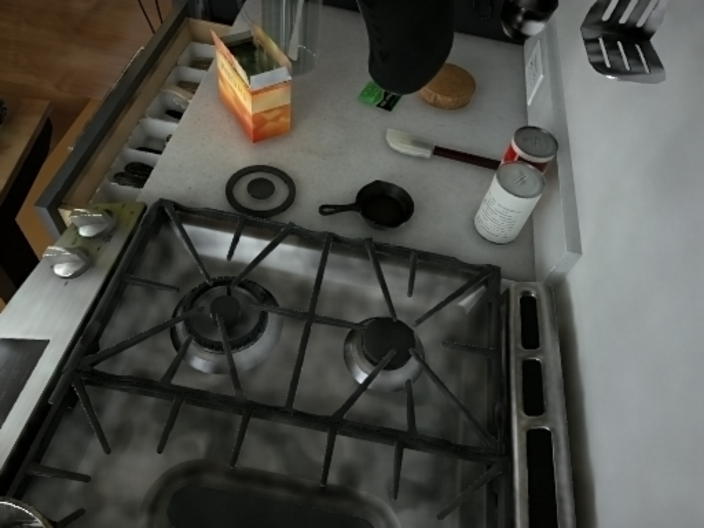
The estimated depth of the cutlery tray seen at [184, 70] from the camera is 120.0 cm.
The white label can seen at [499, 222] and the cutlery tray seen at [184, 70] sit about 81.3 cm from each other.
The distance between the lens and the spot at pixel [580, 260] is 72.0 cm.
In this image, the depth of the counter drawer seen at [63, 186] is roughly 87.8 cm.
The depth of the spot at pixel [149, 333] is 64.0 cm.
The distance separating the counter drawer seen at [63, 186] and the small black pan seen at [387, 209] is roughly 53.7 cm.
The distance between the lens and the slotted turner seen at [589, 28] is 47.8 cm.
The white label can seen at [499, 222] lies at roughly 80.7 cm from the camera.
